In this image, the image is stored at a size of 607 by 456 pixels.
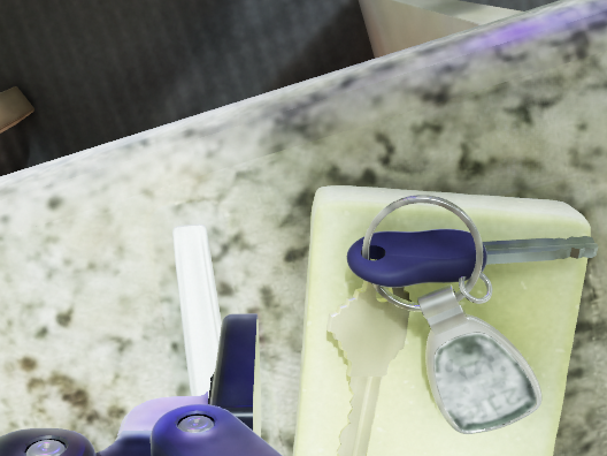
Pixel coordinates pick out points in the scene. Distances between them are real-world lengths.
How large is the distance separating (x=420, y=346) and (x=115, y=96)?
103.3 centimetres

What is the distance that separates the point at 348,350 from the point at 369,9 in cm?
85.4

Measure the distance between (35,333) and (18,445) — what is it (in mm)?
136

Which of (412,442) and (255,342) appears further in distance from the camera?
(412,442)

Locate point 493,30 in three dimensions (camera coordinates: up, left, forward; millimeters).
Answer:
(51, -50, 221)

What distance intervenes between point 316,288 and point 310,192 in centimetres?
2.8

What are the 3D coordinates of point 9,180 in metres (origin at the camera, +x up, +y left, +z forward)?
(0.013, 0.082, 0.233)

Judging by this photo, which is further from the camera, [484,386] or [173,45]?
[173,45]

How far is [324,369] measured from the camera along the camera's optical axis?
0.217m

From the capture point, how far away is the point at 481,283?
21.0 cm

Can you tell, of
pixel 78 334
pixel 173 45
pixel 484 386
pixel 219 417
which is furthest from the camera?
pixel 173 45

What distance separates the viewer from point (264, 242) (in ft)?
0.748

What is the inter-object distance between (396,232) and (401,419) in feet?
0.170

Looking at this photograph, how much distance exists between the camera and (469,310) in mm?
212

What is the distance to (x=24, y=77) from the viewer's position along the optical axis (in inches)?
46.09

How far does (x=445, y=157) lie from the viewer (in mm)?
222

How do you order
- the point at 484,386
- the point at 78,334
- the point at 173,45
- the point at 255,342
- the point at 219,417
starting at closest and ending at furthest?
1. the point at 219,417
2. the point at 255,342
3. the point at 484,386
4. the point at 78,334
5. the point at 173,45

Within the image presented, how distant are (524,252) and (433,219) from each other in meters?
0.022

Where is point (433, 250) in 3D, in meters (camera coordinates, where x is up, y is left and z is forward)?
(-0.005, -0.030, 0.197)

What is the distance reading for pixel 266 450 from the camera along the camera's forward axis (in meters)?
0.104

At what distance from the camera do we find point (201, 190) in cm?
22.3

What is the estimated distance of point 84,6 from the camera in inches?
45.02

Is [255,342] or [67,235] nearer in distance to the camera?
[255,342]
